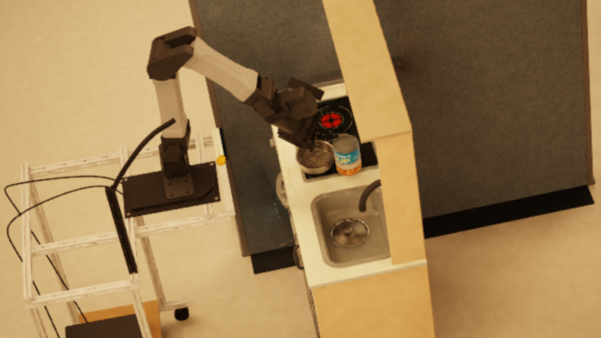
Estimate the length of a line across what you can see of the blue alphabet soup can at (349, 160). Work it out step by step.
True size: about 5.9 cm
Edges: (336, 163), (360, 159)
Size in the image = sqrt((360 - 336)^2 + (163 - 159)^2) = 24 px
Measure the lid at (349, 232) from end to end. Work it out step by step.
True size: about 9.6 cm
Edges: (329, 232), (369, 232)
Size in the image = 369 - 329 = 40 px
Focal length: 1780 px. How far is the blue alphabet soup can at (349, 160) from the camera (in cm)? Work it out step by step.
Depth = focal length * true size / size in the image = 1780 * 5.9 / 24 = 437.6 cm
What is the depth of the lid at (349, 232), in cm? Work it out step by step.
Depth = focal length * true size / size in the image = 1780 * 9.6 / 40 = 427.2 cm
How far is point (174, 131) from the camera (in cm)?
427.4
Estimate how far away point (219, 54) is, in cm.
414.2
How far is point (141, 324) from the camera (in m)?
4.31
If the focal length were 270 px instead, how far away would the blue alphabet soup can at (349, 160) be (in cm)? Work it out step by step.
Depth = focal length * true size / size in the image = 270 * 5.9 / 24 = 66.4 cm
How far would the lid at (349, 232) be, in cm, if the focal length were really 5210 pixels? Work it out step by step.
Depth = focal length * true size / size in the image = 5210 * 9.6 / 40 = 1250.4 cm
